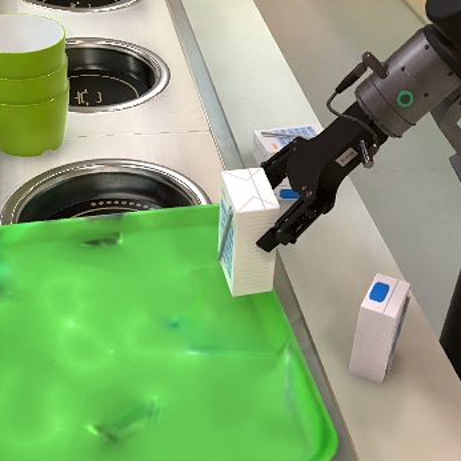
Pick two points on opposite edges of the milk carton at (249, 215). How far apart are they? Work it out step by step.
Real size ≈ 12.0 cm
Edge pixels: (246, 294), (251, 168)
Size in the image = √((251 - 246)² + (294 - 168)²) = 126 px
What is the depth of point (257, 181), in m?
0.709
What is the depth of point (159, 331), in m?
0.749
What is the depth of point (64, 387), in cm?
68.4
